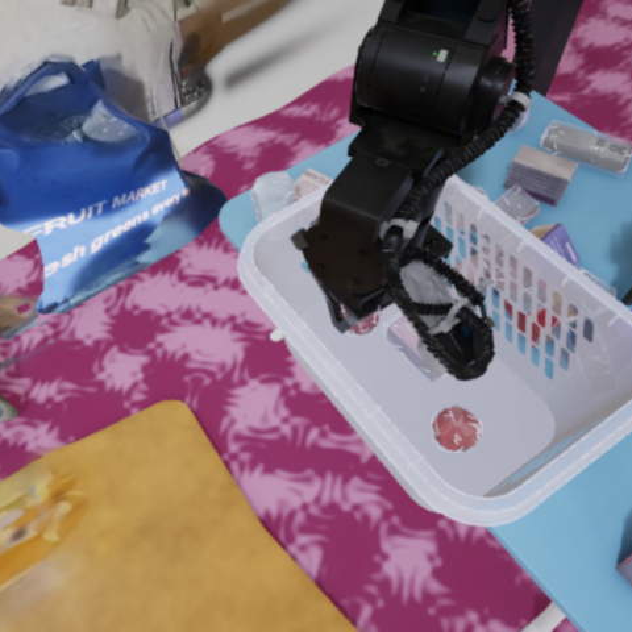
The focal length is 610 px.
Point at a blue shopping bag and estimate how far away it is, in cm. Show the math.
Location: (70, 146)
Endpoints: (17, 59), (140, 270)
Span in the image = √((140 - 17)² + (270 - 59)²) = 244 px
Physical span ≈ 34.3 cm
Distance = focal length · physical span / span in the image = 610 · 34.3 / 244 = 85.8 cm
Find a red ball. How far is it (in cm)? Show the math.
Location: (447, 433)
Endpoints: (429, 429), (482, 429)
Span in the image = 482 - 429 = 53 px
Physical span ≈ 4.1 cm
Distance = focal length · physical span / span in the image = 610 · 4.1 / 53 = 47.2 cm
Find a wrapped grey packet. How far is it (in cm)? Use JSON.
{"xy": [572, 140], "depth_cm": 66.4}
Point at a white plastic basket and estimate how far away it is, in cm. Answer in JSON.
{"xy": [622, 400], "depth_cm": 42.1}
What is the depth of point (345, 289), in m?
0.395
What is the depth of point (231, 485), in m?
0.754
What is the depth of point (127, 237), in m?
0.926
